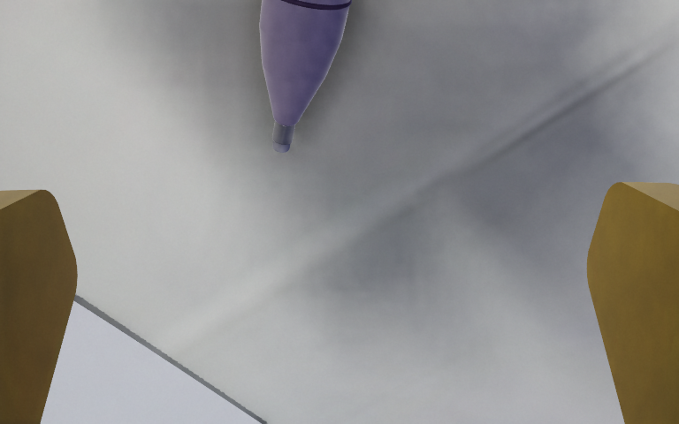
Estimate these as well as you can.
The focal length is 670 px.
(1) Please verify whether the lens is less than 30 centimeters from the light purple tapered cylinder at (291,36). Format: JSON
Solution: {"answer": true}
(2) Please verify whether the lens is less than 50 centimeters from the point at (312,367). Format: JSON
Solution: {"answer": true}
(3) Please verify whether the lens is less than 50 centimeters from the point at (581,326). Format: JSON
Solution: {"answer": true}
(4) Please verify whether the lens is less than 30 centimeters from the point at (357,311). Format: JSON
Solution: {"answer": true}
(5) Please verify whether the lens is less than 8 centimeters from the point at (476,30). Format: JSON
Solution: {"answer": false}
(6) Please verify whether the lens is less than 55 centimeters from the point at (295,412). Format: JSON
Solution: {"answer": true}
